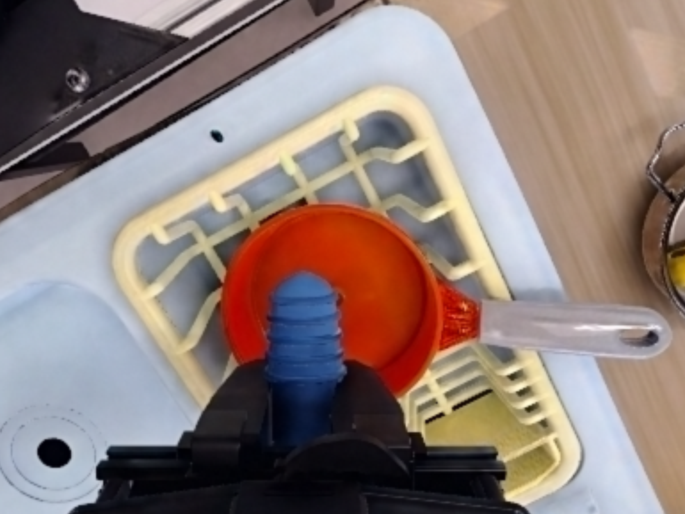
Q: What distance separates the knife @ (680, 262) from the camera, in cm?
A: 30.0 centimetres.
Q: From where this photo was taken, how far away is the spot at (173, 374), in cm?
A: 23.3 centimetres.
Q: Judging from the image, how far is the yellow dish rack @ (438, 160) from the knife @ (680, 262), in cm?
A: 16.6 centimetres.
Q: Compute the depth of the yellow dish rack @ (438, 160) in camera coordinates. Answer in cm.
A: 21.4 centimetres.
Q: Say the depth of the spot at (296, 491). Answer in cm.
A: 12.0 centimetres.
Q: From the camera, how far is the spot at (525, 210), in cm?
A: 22.7 centimetres.
